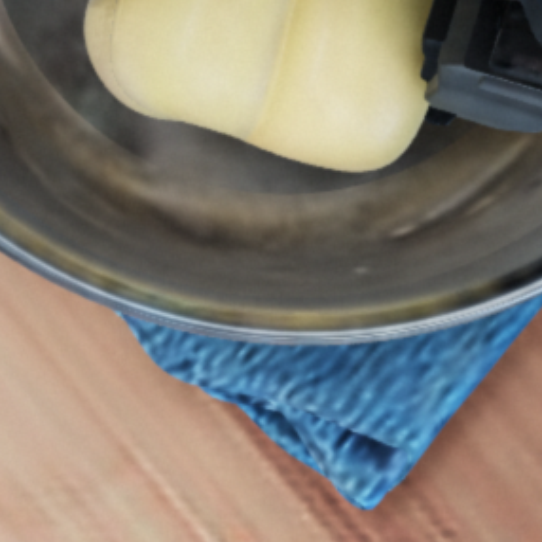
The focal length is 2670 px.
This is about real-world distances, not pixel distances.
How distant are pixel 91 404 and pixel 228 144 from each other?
0.04 meters

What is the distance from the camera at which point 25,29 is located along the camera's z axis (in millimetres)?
336

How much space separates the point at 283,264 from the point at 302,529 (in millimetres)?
36

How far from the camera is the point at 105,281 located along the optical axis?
28.8cm

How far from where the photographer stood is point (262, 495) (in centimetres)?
34.1

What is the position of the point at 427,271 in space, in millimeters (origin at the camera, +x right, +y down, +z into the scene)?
(19, 0, 320)

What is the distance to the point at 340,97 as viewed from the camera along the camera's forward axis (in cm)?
29.0

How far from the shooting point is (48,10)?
337 millimetres

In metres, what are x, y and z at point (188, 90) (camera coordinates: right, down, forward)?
(-0.009, -0.020, 0.291)

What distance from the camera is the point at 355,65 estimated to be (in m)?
0.29

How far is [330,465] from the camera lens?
1.098ft

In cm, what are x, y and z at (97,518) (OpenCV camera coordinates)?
(-2.2, 3.1, 34.0)

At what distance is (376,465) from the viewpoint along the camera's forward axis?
1.098 ft

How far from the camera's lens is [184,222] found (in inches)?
13.12
